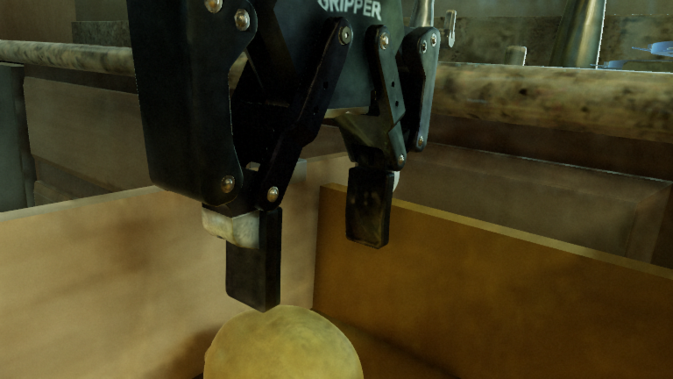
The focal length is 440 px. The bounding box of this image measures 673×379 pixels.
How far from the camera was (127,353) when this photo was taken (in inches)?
7.46

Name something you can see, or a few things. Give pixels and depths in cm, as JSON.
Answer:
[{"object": "blue container lid", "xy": [662, 47], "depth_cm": 40.4}]

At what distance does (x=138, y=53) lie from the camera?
0.385 feet

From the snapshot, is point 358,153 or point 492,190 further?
point 492,190

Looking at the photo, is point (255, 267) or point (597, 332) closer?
point (255, 267)

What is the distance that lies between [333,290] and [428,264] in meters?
0.074

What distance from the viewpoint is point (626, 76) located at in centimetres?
20.0

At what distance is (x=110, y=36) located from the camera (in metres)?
1.635

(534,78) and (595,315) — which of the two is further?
(534,78)

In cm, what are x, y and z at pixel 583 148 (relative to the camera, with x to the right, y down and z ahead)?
(14.2, -2.3, 25.1)

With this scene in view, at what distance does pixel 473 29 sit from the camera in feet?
2.753

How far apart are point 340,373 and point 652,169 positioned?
19.7 cm

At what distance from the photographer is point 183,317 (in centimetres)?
21.0

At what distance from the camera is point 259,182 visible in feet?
0.439

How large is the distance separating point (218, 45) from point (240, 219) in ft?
0.174

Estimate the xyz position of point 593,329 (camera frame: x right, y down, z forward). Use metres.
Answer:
(0.114, 0.062, 0.193)

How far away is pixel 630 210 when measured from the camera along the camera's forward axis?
230mm

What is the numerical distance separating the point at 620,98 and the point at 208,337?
0.755 feet
